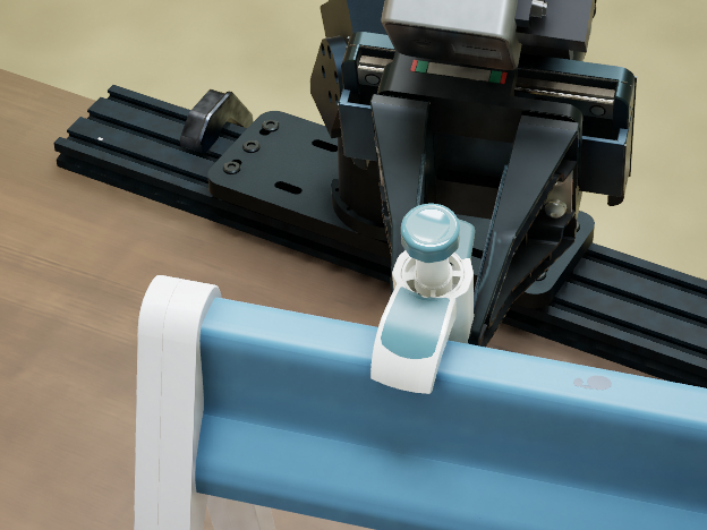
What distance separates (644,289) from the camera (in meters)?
1.07

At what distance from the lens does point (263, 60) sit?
2.49 meters

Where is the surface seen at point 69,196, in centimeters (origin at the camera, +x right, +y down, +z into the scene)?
(-15.7, -3.8, 116.4)

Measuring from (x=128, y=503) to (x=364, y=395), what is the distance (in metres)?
0.33

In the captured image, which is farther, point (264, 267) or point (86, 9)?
point (86, 9)

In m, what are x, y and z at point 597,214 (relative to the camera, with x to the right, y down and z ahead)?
(0.263, -0.054, 2.275)

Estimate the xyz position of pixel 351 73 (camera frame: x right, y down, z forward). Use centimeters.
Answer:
(-0.1, -6.8, 74.2)

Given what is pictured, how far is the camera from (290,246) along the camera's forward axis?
1127 mm

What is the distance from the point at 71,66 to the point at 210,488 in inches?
71.64

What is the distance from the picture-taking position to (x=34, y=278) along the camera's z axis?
3.658 feet

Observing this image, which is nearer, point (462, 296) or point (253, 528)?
point (462, 296)

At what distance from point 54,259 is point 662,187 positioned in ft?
4.21

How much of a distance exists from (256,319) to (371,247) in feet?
1.29

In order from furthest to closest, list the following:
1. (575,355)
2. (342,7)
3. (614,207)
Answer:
(614,207) > (575,355) > (342,7)

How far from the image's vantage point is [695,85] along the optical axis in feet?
8.01

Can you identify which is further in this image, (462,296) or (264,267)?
(264,267)

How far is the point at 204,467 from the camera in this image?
717mm

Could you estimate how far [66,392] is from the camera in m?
1.05

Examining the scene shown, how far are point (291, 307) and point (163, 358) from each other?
0.40 metres

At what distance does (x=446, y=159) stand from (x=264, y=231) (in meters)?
0.38

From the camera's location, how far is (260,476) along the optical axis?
28.05 inches

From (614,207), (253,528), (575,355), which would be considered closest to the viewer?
(253,528)

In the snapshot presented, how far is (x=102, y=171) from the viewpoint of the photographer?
117.0 cm
